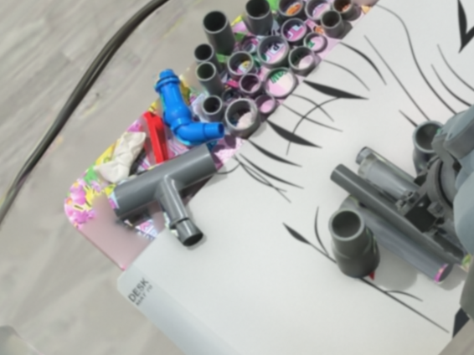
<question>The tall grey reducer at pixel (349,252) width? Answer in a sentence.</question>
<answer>In reality, the tall grey reducer at pixel (349,252) is 0.04 m wide.</answer>
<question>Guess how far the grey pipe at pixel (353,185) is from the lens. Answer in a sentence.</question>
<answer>The picture puts the grey pipe at pixel (353,185) at a depth of 2.03 m.</answer>
